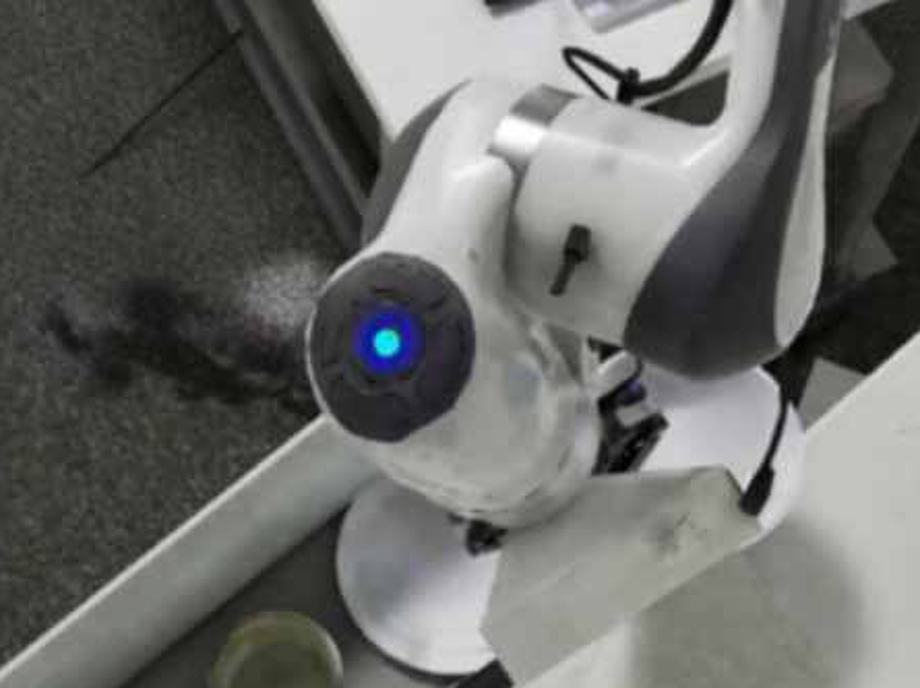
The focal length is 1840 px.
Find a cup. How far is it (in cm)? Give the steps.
Position in the image: (273, 662)
Endpoints: (209, 677), (341, 677)
Apparent span = 341 - 209 = 132 px
Actual span ~ 8.8 cm
Depth = focal length * actual span / apparent span = 1840 * 8.8 / 132 = 122.7 cm
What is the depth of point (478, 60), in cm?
140.0
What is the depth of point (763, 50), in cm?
71.5
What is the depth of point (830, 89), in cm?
74.2
